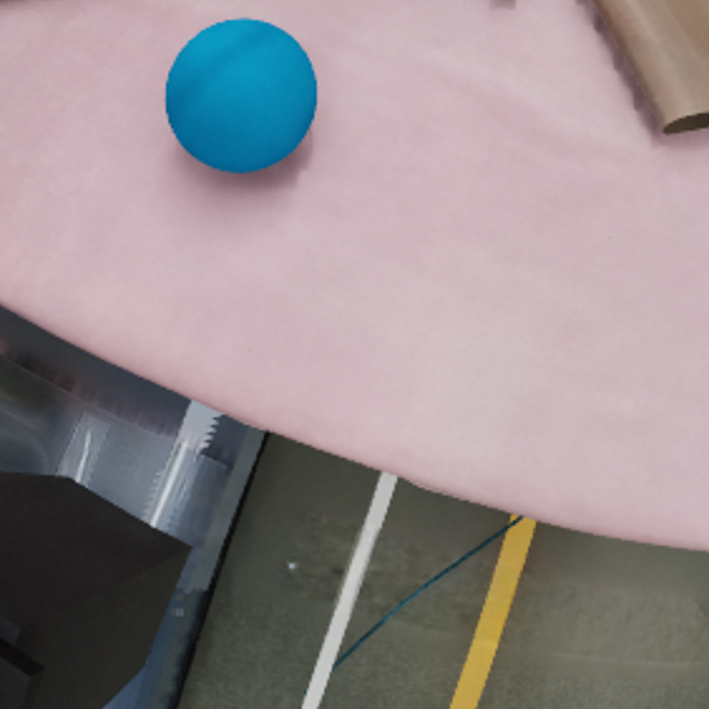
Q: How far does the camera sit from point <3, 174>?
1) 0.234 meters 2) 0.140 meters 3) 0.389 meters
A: 1) 0.234 meters
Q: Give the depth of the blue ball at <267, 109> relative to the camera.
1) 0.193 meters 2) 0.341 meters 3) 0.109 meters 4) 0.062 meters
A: 1) 0.193 meters
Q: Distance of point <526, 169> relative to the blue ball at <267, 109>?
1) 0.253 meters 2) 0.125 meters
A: 2) 0.125 meters
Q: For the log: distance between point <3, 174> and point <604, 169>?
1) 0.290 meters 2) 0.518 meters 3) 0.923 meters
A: 1) 0.290 meters
